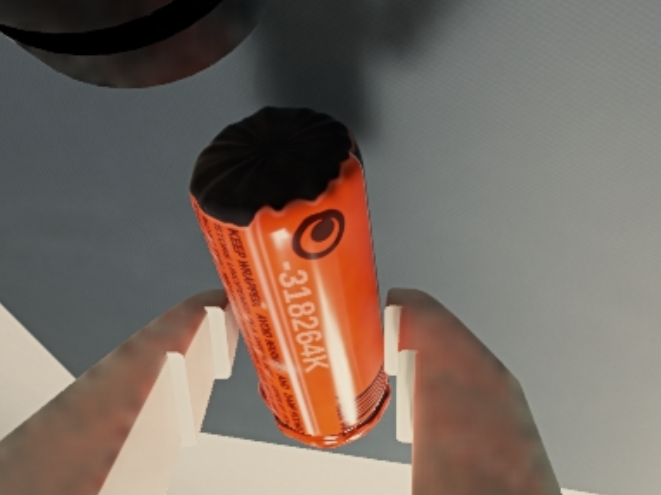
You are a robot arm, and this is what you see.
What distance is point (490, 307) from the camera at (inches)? About 5.6 inches
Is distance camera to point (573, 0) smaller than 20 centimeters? Yes
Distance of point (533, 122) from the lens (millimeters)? About 100 millimeters
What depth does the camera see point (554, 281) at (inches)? About 5.0 inches
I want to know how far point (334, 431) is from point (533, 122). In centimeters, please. About 5.8 centimeters
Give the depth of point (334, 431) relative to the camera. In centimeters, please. About 9.6 centimeters
